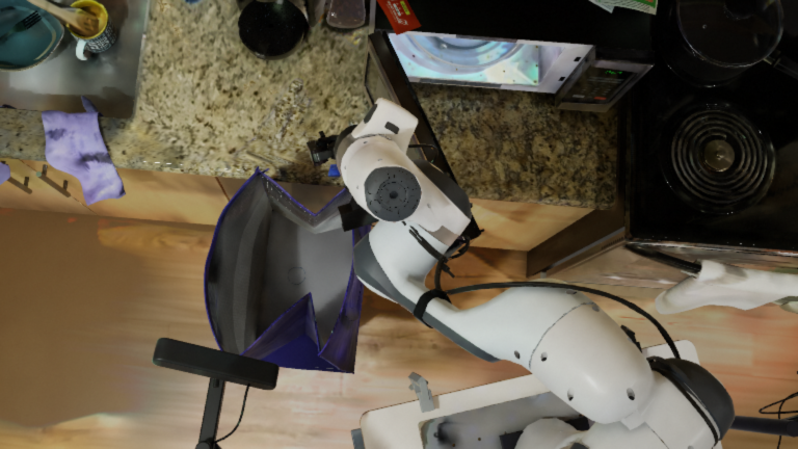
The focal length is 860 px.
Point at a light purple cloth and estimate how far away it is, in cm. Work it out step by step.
Pixel: (71, 148)
Edges: (67, 113), (93, 202)
Size in the image = sqrt((93 - 67)**2 + (202 - 113)**2) = 93 px
True size ~ 17.7 cm
Distance = focal length * true size / size in the image = 860 * 17.7 / 93 = 163.7 cm
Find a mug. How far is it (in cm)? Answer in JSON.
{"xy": [106, 24], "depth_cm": 172.5}
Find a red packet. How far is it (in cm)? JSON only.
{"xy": [396, 12], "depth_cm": 140.7}
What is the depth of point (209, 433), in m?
1.23
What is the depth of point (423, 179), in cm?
107.4
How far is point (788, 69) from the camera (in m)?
1.61
